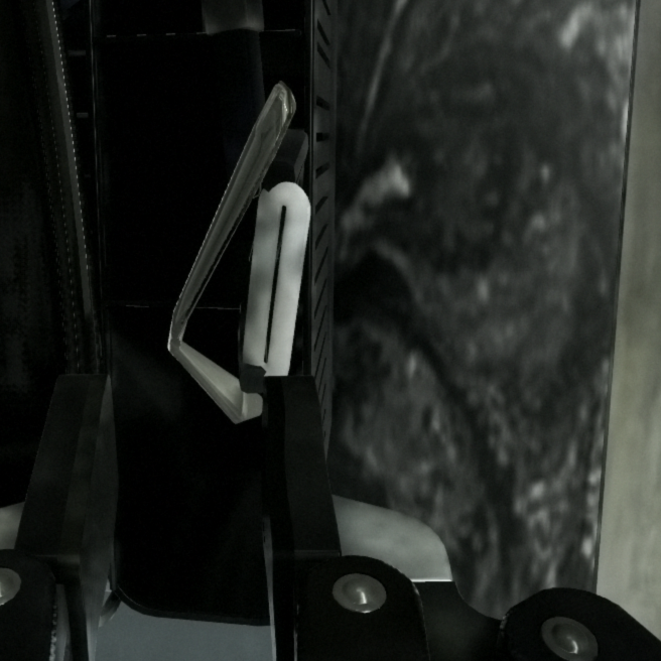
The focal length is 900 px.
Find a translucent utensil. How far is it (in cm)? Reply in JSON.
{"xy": [208, 259], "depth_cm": 21.8}
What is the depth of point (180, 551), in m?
0.306
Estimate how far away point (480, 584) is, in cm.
41.9
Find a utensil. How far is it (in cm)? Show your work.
Position in the image: (274, 209)
Edge pixels: (250, 249), (304, 256)
Size in the image = √((304 - 250)² + (256 - 249)²) = 54 px
Real size ≈ 1.3 cm
Depth = focal length · real size / size in the image = 900 · 1.3 / 54 = 21.7 cm
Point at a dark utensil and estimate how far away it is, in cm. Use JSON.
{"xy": [233, 16], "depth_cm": 19.5}
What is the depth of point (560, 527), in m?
0.406
